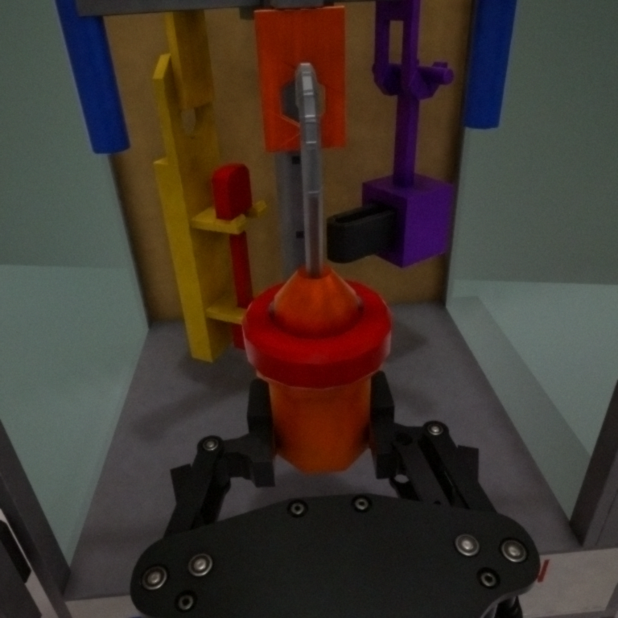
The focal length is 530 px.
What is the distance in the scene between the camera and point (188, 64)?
0.20 meters

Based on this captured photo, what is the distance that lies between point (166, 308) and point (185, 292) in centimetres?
8.8

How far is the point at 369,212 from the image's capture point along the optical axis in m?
0.24

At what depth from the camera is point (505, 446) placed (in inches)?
9.17

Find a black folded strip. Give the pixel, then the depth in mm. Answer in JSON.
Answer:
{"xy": [351, 236], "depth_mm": 229}

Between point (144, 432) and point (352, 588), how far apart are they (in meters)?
0.16

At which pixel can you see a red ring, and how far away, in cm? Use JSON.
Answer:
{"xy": [314, 361], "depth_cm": 13.2}

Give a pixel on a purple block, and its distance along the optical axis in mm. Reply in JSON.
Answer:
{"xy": [427, 220], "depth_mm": 243}

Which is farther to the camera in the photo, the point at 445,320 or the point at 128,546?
the point at 445,320

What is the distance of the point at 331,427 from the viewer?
0.15 metres

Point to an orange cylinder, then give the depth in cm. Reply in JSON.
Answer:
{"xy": [317, 307], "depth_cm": 13.7}

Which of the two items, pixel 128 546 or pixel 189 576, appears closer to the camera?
pixel 189 576

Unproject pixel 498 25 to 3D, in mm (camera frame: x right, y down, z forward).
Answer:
(54, -81, 151)

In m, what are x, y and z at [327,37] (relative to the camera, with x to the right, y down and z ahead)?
(0.005, -0.070, 0.136)

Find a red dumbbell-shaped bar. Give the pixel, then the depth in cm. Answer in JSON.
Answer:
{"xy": [231, 199], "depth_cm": 21.7}

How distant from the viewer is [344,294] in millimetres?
141

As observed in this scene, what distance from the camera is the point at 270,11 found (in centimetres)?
13.1

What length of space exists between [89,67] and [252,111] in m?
0.13

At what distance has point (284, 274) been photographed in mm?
226

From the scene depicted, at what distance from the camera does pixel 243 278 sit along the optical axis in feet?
0.79

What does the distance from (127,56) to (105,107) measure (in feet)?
0.41

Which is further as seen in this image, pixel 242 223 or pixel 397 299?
pixel 397 299
